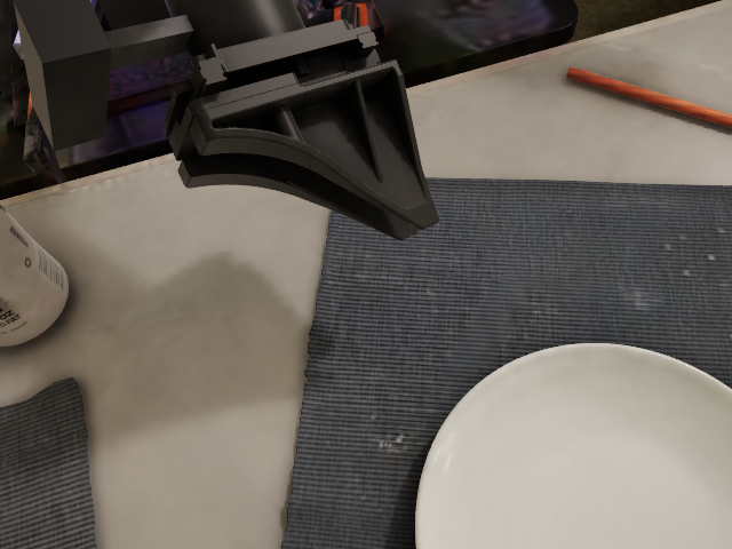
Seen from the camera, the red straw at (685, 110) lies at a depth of 445 millimeters.
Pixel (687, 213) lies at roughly 410 millimeters from the camera.
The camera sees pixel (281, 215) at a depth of 436 millimeters.
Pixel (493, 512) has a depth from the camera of 328 millimeters.
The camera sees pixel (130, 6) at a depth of 529 millimeters.
